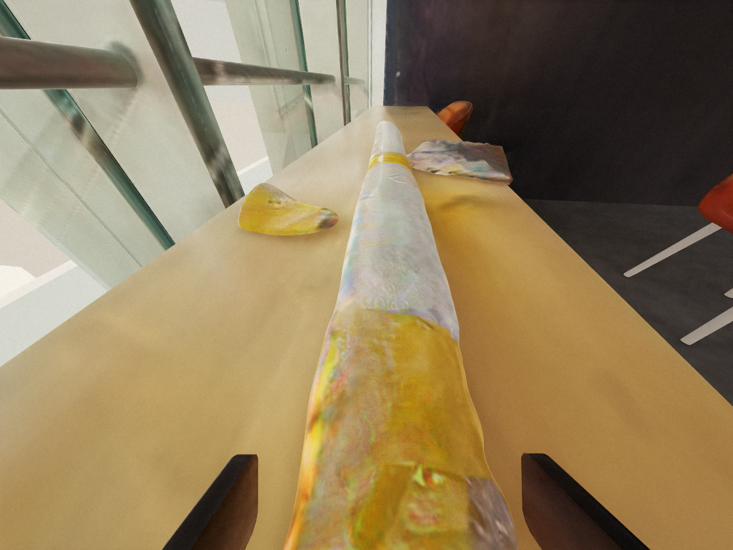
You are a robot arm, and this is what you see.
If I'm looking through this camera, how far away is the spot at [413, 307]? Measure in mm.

102 millimeters

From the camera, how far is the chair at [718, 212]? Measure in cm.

96.5 centimeters

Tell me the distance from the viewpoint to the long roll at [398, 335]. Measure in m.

0.092 meters

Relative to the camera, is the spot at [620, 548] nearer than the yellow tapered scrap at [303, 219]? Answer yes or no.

Yes

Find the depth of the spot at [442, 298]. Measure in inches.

4.3 inches

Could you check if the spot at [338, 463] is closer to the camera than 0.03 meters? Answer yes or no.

No

